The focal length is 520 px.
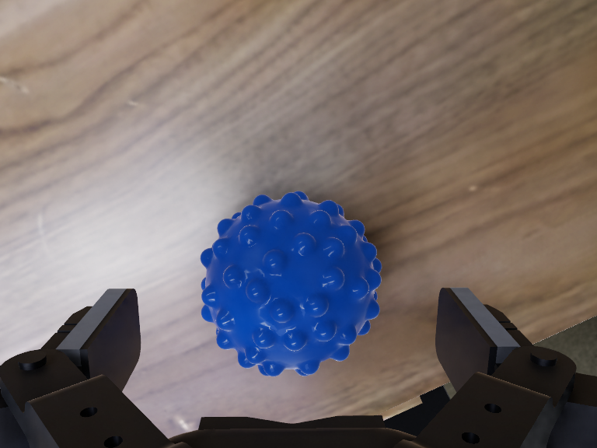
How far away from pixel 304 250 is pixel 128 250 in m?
0.088

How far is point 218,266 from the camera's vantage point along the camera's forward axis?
0.532ft

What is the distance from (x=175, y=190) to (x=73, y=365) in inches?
4.23

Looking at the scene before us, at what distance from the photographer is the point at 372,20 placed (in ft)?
0.610

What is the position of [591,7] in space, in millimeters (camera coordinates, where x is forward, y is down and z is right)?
(186, -77, 104)

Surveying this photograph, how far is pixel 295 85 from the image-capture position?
0.191 metres

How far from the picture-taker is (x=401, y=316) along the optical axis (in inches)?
8.47

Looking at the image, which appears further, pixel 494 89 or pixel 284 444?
pixel 494 89

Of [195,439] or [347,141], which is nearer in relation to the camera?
[195,439]

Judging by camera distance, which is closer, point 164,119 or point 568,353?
point 164,119

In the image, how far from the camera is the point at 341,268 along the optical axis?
0.512 ft

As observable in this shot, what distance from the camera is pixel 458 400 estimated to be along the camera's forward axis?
0.082 meters

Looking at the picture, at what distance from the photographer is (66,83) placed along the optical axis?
190 millimetres

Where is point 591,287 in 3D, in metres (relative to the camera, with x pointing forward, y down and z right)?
(0.213, 0.026, 0.120)

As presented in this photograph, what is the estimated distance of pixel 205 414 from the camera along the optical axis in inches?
8.89

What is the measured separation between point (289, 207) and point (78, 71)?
9.5cm

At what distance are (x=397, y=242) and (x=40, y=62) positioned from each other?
14.9 cm
